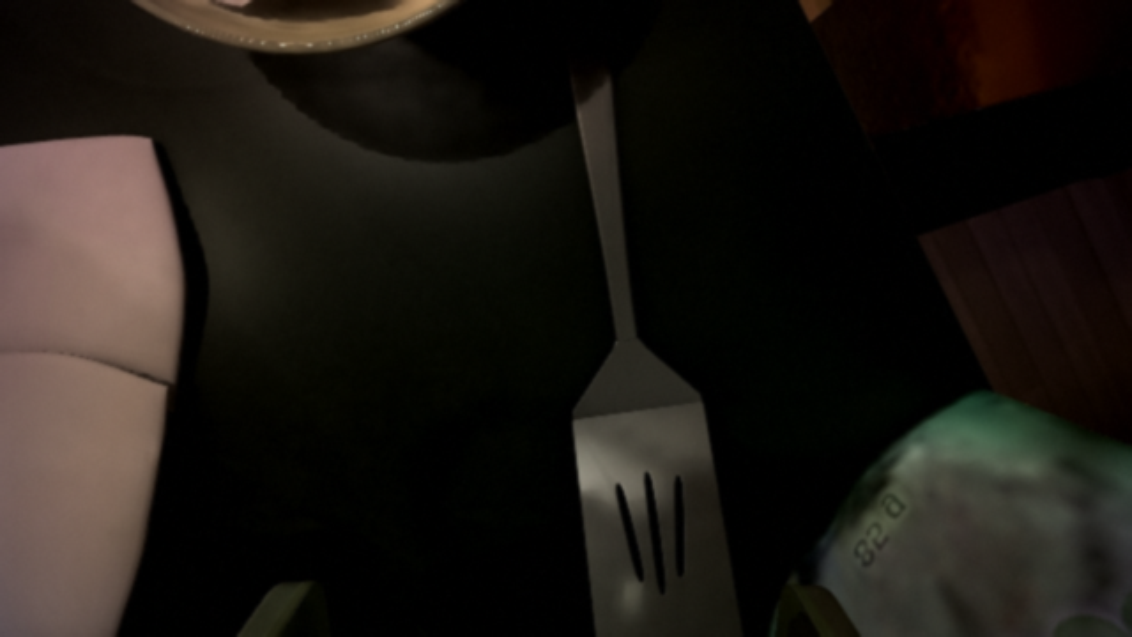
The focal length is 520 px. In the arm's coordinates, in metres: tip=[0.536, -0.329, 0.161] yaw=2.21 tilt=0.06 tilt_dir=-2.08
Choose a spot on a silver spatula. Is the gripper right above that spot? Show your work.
Silver spatula: pixel (632, 393)
Where the gripper would land: (568, 370)
Error right in the picture: about 0.026 m
Error up in the picture: about -0.009 m
Picture right, in the arm's axes = (cos(yaw), sin(yaw)) = (cos(2.21), sin(2.21)) = (-0.597, 0.803)
Picture up, in the arm's axes = (-sin(yaw), cos(yaw)) = (-0.803, -0.597)
Move = error right * picture right + error up * picture up = 0.026 * (-0.597, 0.803) + (-0.009) * (-0.803, -0.597) = (-0.008, 0.026) m
Goal = tip + move = (0.536, -0.329) + (-0.008, 0.026) = (0.528, -0.303) m
Length of the move = sqrt((-0.008)^2 + 0.026^2) = 0.027 m
Lined up (within 0.02 m)? 0.027 >= 0.02, so no
